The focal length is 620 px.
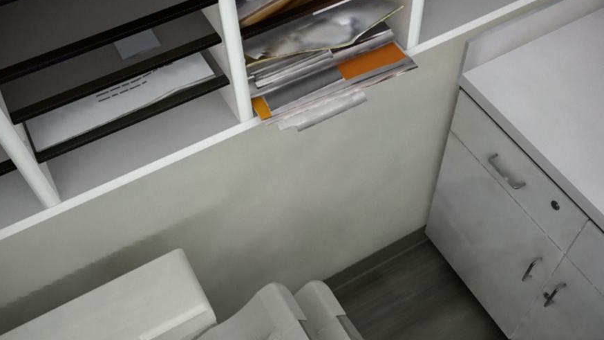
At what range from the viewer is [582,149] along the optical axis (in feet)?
4.55

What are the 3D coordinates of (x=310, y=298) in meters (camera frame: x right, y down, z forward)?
(0.016, 0.237, 1.146)

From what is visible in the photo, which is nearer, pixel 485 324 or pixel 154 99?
pixel 154 99

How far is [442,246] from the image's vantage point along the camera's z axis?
2070 mm

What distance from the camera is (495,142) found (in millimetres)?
1524

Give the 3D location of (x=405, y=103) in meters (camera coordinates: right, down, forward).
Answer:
(0.254, -0.163, 1.525)

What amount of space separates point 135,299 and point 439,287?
4.315 feet

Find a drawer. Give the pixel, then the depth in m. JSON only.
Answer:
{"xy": [598, 270], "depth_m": 1.378}

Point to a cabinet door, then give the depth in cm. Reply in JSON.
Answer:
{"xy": [468, 234], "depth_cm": 186.7}

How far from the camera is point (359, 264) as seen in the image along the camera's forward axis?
2102 millimetres

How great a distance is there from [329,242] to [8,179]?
1.23 meters

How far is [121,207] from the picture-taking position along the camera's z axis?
1.27m

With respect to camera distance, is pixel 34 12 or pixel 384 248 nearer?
pixel 34 12

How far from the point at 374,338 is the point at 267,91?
56.85 inches

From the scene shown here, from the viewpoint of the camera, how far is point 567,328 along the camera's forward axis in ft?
5.23

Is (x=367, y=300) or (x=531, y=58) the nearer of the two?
(x=531, y=58)

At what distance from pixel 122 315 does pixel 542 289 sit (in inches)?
43.64

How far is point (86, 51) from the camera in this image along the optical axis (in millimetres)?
578

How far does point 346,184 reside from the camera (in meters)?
1.67
